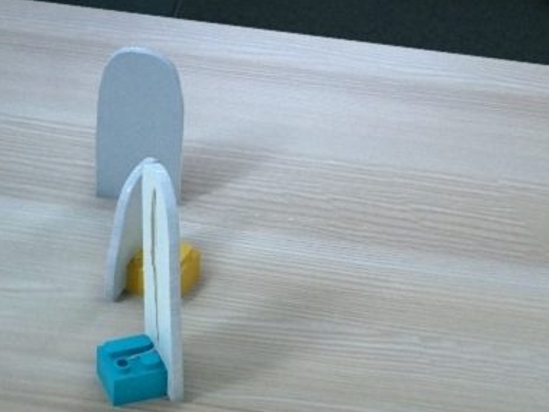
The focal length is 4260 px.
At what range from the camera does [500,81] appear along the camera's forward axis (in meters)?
2.644

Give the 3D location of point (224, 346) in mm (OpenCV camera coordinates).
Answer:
(-28, 80, 2430)

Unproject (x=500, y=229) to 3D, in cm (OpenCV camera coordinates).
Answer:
(13.4, 1.4, 252.5)

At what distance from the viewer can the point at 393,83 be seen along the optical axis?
8.657 ft

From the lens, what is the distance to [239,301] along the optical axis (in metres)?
2.463

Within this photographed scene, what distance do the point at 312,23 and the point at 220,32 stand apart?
1309mm

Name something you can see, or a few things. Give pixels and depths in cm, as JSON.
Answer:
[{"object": "narrow brown leaf white card", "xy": [155, 370], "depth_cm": 238.1}]

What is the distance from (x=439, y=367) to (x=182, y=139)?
21.6cm

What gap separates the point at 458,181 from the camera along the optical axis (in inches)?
100.82

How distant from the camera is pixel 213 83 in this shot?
263.3 centimetres

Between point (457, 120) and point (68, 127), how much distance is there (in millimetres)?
238

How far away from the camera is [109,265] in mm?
2441

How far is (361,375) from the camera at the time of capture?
7.919 ft

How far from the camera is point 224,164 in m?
2.567

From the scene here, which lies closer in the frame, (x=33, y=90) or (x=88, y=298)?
(x=88, y=298)

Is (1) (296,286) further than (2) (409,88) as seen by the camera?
No

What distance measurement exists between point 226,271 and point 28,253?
116 mm
